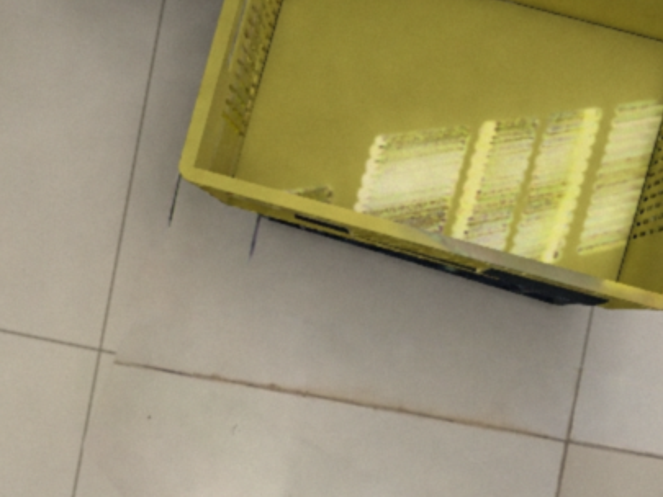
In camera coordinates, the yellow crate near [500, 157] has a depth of 1.61 meters.
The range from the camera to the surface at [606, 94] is 1.61 meters.
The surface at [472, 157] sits 1.62 meters from the camera.
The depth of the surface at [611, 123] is 1.61 meters.
